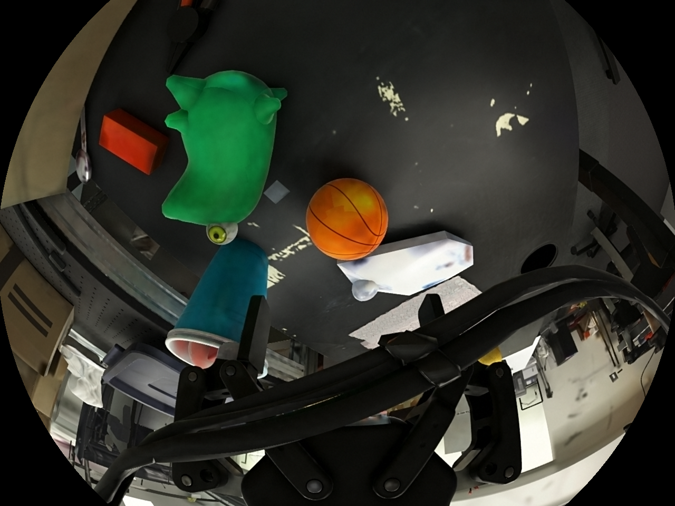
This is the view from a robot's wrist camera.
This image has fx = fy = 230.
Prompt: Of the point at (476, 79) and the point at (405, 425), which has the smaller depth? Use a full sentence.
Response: Looking at the point at (476, 79) and the point at (405, 425), the camera sits closer to the point at (405, 425).

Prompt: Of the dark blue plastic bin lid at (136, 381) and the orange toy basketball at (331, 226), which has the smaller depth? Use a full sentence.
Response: Looking at the dark blue plastic bin lid at (136, 381) and the orange toy basketball at (331, 226), the camera sits closer to the orange toy basketball.

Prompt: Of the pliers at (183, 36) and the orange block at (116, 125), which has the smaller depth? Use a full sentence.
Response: Looking at the pliers at (183, 36) and the orange block at (116, 125), the camera sits closer to the pliers.

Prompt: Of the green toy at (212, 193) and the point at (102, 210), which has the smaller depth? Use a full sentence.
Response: Looking at the green toy at (212, 193) and the point at (102, 210), the camera sits closer to the green toy at (212, 193).

